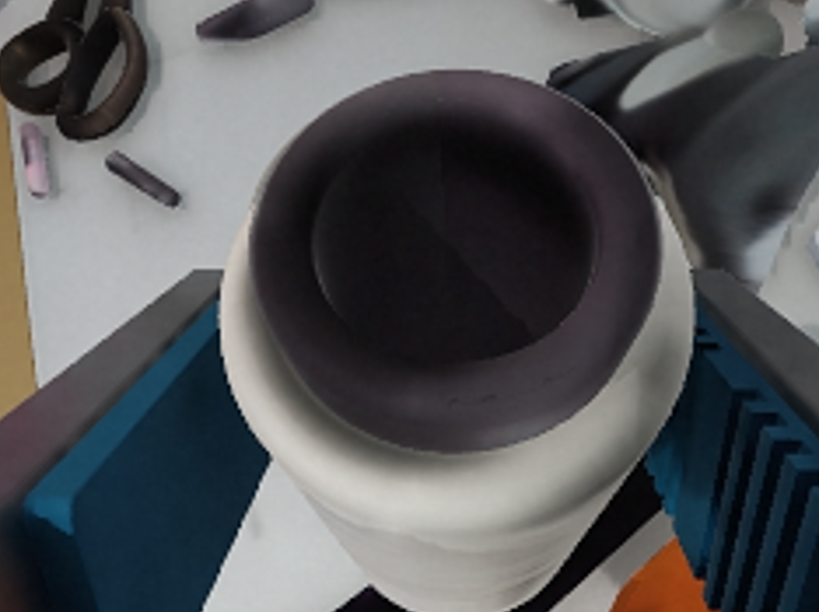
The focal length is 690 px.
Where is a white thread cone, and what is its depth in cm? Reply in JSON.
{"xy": [397, 299], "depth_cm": 8.5}
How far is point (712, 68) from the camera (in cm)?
32.4
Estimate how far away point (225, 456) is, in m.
0.069
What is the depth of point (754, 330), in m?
0.064
